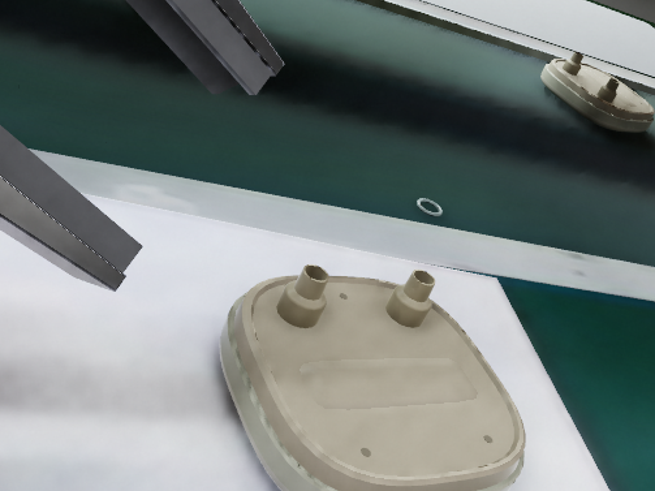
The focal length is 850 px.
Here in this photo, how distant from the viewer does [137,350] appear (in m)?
0.308

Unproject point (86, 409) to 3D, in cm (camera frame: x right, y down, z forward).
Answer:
(-7.5, 5.1, 28.0)

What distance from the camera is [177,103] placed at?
50.4 centimetres

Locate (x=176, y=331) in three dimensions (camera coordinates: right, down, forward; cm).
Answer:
(-5.5, 3.1, 32.4)

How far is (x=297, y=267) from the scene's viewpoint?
1.265 ft

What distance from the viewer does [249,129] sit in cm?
51.1

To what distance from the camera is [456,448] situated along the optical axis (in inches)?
11.47

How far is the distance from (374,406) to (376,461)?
0.95 inches

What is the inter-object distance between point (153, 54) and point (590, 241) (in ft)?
1.026

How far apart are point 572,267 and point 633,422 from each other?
0.410 feet

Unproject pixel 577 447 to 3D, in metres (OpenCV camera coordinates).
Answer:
(0.105, 0.085, 0.356)

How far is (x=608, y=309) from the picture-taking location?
1.550 ft

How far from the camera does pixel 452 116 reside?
25.90 inches

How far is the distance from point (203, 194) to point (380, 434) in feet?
0.565

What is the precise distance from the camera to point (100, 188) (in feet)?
1.264

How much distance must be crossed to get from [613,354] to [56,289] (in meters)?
0.275

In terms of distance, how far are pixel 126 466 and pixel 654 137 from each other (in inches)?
27.69

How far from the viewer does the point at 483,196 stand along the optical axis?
0.561 meters
